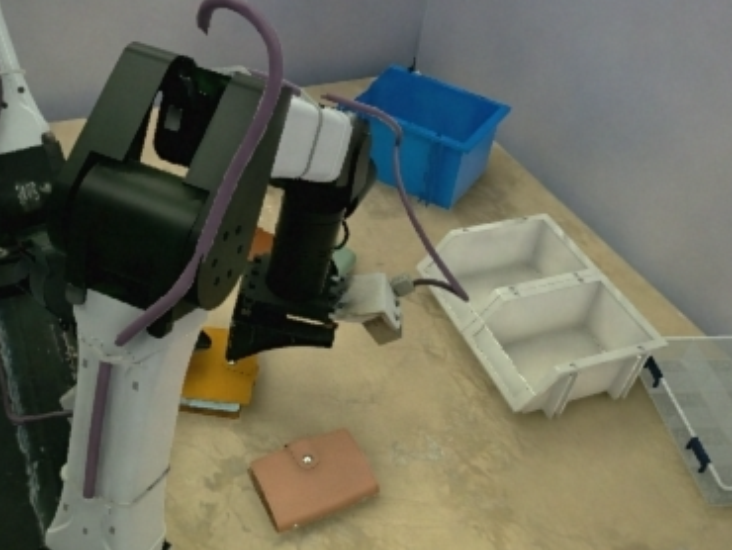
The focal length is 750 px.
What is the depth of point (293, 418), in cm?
79.3
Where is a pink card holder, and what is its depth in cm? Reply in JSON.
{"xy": [329, 483], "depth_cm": 71.5}
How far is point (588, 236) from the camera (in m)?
1.07
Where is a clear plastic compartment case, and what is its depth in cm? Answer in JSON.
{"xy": [701, 398], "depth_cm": 81.2}
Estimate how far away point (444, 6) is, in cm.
131.4
